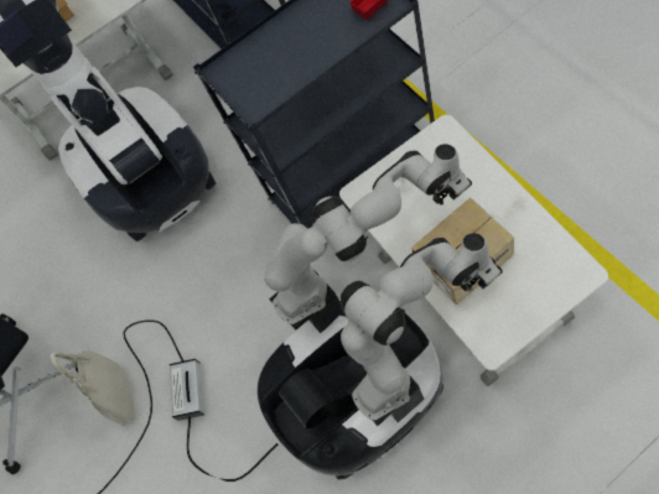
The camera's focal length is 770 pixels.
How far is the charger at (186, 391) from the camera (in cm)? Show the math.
Physical span ≈ 25.3 cm
Edge pixels: (184, 361), (188, 415)
Span in the image = √((188 - 184)² + (415 - 361)²) = 54 px
Distance from the camera = focal length · physical span / span in the image = 770 · 25.3 / 54 = 360.8 cm
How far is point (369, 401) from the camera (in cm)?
275.0
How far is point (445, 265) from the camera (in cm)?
248.7
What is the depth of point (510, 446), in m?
3.28
